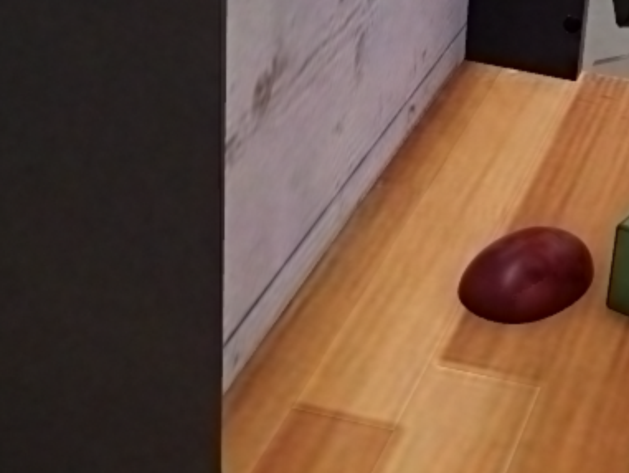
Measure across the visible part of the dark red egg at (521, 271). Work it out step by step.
True span ≈ 2.9 cm
Edges: (503, 234), (545, 317)
Span in the image = √((545 − 503)² + (317 − 234)²) = 93 px
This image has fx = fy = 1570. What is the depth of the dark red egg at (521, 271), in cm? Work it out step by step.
Depth = focal length × true span ÷ span in the image = 1570 × 2.9 ÷ 93 = 49.0 cm
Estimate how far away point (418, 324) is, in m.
0.442
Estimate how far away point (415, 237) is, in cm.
48.3
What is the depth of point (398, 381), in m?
0.419
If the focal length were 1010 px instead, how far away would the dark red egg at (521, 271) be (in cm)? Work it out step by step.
Depth = focal length × true span ÷ span in the image = 1010 × 2.9 ÷ 93 = 31.5 cm
